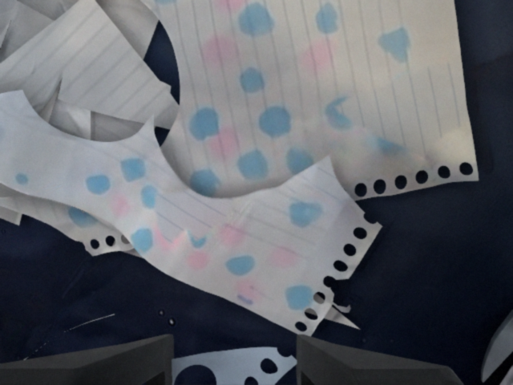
Distance from the fingertips to the spotted white paper sheet seen at [323, 74]: 4.6 inches.
From the fingertips, the distance to the pointed paper offcut seen at [335, 316] comes to 2.5 inches.
